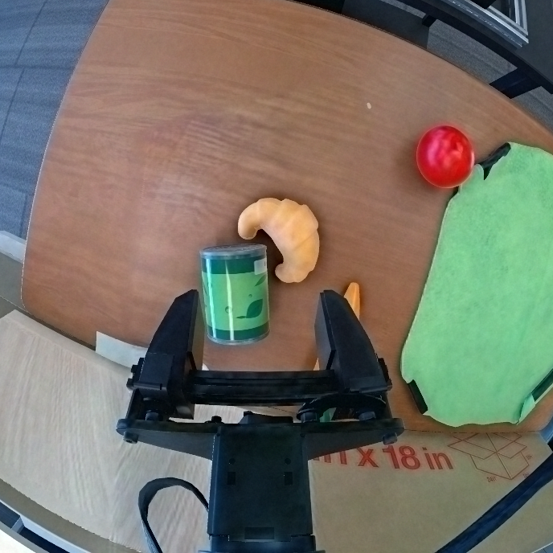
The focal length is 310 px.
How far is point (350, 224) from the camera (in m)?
0.23
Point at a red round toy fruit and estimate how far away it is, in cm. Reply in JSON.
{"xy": [437, 156], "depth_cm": 18.0}
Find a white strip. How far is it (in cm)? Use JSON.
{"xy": [117, 355], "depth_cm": 23.7}
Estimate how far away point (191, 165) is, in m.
0.22
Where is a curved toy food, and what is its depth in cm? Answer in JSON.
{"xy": [298, 242], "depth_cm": 20.2}
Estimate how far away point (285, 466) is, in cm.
7.1
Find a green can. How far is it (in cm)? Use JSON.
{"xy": [243, 273], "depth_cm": 18.7}
